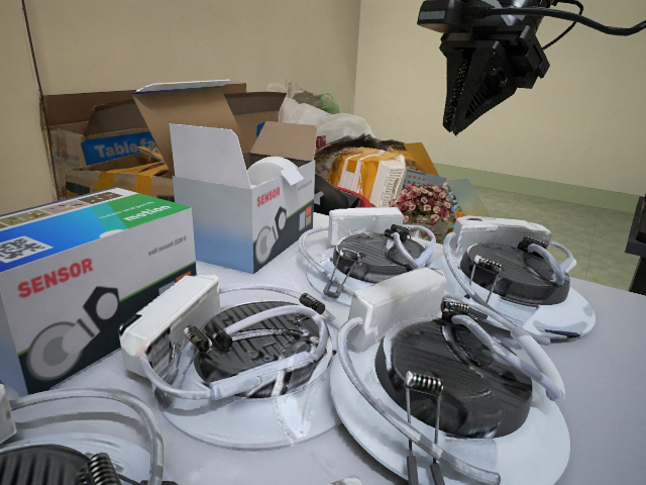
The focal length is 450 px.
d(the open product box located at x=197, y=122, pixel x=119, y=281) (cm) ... 20.0
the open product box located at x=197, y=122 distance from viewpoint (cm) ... 40.9
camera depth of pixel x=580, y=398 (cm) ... 24.8
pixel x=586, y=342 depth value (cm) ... 30.0
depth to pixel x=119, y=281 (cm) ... 25.9
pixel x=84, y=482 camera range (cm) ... 16.1
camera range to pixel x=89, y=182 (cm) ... 119.2
